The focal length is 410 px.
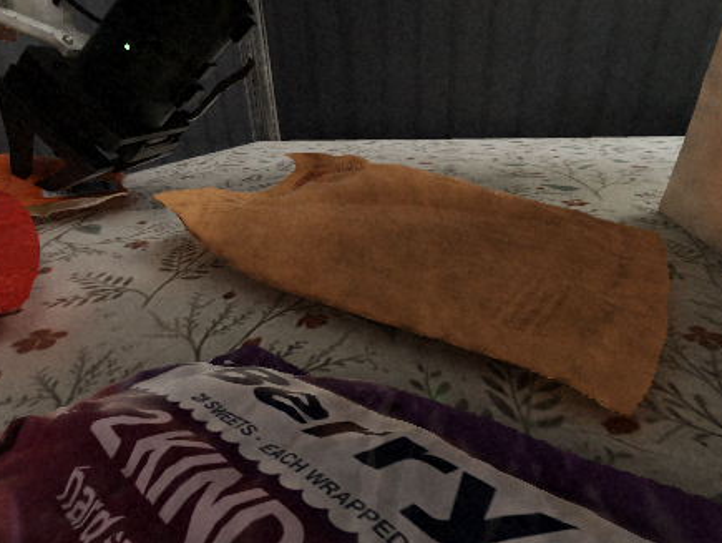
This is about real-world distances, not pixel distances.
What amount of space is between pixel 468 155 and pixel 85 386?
47.5 centimetres

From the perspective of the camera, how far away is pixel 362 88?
750 mm

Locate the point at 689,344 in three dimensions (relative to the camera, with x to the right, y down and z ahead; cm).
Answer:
(11.0, 2.5, 13.0)

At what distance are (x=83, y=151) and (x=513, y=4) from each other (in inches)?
24.36

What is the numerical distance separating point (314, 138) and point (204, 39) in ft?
1.798

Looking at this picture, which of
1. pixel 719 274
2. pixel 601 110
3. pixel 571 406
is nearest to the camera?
pixel 571 406

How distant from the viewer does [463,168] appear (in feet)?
1.430

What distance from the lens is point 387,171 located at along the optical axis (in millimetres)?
248

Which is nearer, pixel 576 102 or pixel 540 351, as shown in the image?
pixel 540 351

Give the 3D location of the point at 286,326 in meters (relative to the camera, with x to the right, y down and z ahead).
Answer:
(-0.028, 0.022, 0.155)

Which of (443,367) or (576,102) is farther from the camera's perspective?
(576,102)

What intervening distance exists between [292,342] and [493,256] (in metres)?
0.090

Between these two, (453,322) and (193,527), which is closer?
(193,527)

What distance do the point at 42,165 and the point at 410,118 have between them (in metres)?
0.560

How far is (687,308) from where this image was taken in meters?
0.152

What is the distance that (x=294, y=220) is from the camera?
0.703 ft

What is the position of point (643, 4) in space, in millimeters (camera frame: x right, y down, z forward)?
(388, -360, 594)

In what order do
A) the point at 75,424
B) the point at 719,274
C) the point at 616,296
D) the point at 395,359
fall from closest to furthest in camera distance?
the point at 75,424, the point at 395,359, the point at 616,296, the point at 719,274

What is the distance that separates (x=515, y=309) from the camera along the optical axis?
13.8 cm

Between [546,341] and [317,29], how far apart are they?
752 millimetres

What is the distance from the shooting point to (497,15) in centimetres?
65.0

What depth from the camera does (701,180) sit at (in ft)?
0.686

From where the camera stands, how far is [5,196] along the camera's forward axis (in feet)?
0.731
